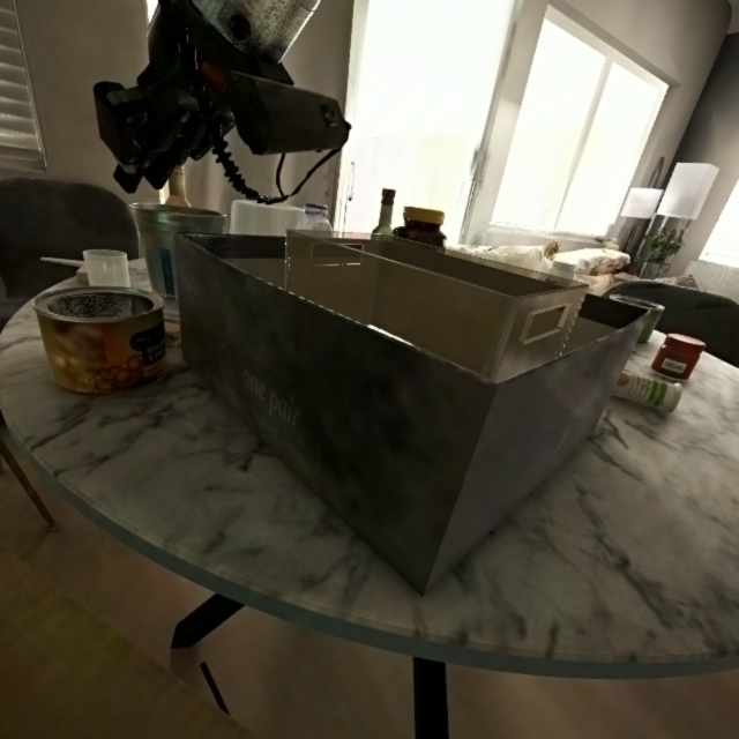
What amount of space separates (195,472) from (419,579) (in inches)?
5.78

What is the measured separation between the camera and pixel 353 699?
0.754 metres

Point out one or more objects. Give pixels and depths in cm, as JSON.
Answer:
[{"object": "open can", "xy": [95, 345], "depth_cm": 27.3}, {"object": "white tube", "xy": [656, 389], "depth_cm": 40.5}, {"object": "small red jar", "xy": [670, 359], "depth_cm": 50.9}, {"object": "white plastic scoop", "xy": [116, 262], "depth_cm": 48.7}]

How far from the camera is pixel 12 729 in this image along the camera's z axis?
14.0 centimetres

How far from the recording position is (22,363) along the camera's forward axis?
317mm

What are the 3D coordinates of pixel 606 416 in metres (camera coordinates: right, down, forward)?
(0.243, 0.048, 0.385)

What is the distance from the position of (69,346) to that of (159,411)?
7.6 centimetres

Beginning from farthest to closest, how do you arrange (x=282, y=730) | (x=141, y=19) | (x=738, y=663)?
(x=141, y=19) → (x=282, y=730) → (x=738, y=663)

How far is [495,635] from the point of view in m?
0.170

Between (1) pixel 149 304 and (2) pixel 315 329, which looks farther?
(1) pixel 149 304

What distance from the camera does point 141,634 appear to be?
2.634 ft

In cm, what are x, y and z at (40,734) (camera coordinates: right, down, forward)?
(-12.2, 13.6, 14.0)

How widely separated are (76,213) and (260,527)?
63.72 inches

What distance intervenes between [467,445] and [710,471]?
311mm

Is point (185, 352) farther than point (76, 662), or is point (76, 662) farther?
point (185, 352)

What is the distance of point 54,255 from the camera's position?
1.315m

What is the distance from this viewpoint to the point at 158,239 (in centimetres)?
40.0

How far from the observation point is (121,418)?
10.63 inches
